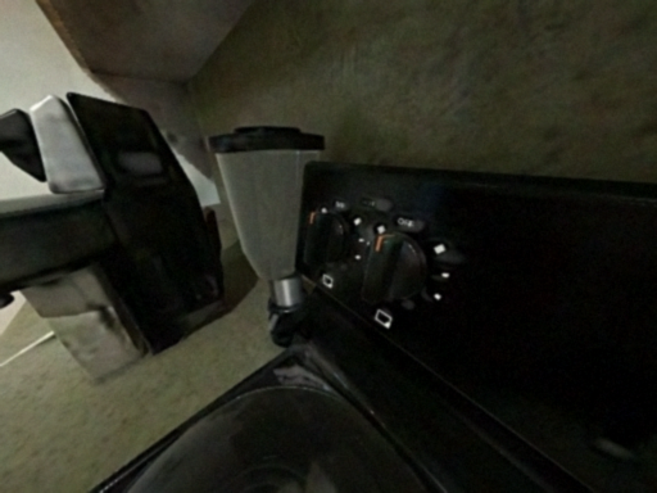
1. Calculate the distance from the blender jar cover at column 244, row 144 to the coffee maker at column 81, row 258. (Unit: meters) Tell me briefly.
0.263 m
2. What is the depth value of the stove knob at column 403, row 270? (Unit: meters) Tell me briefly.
0.141 m from the camera.
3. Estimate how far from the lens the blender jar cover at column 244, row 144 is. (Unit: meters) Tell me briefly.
Its depth is about 0.200 m.
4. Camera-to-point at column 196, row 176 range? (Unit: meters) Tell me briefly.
0.946 m or so.
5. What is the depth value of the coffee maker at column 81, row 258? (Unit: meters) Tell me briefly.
0.251 m from the camera.
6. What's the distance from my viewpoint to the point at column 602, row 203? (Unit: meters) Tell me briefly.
I'd say 0.086 m.
